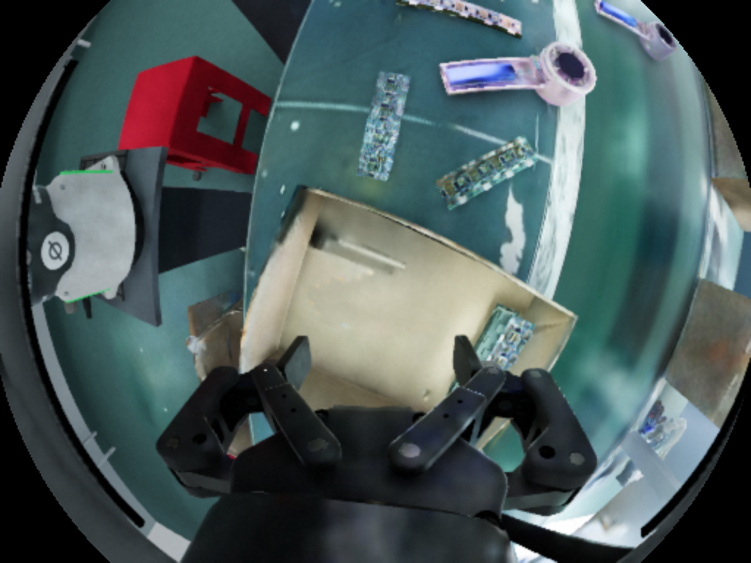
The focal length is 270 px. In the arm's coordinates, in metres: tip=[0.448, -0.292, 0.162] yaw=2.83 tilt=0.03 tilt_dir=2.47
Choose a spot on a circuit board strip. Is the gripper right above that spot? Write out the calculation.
Circuit board strip: pixel (515, 25)
Going straight down, the gripper lands at: (383, 294)
Error right in the image: about 0.161 m
Error up in the image: about 0.315 m
Image right, in the arm's axes = (cos(yaw), sin(yaw)) = (cos(2.83), sin(2.83)) = (-0.952, 0.307)
Image up, in the arm's axes = (-sin(yaw), cos(yaw)) = (-0.307, -0.952)
Move = error right * image right + error up * image up = 0.161 * (-0.952, 0.307) + 0.315 * (-0.307, -0.952) = (-0.250, -0.250) m
New position = tip + move = (0.448, -0.292) + (-0.250, -0.250) = (0.198, -0.542) m
Distance to move = sqrt((-0.250)^2 + (-0.250)^2) = 0.354 m
Lined up (within 0.02 m)? 0.354 >= 0.02, so no
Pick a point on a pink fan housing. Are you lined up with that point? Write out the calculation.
Pink fan housing: pixel (556, 85)
Going straight down, the gripper lands at: (383, 294)
Error right in the image: about 0.169 m
Error up in the image: about 0.211 m
Image right, in the arm's axes = (cos(yaw), sin(yaw)) = (cos(2.83), sin(2.83)) = (-0.952, 0.307)
Image up, in the arm's axes = (-sin(yaw), cos(yaw)) = (-0.307, -0.952)
Move = error right * image right + error up * image up = 0.169 * (-0.952, 0.307) + 0.211 * (-0.307, -0.952) = (-0.226, -0.149) m
New position = tip + move = (0.448, -0.292) + (-0.226, -0.149) = (0.222, -0.441) m
Distance to move = sqrt((-0.226)^2 + (-0.149)^2) = 0.271 m
Lined up (within 0.02 m)? 0.271 >= 0.02, so no
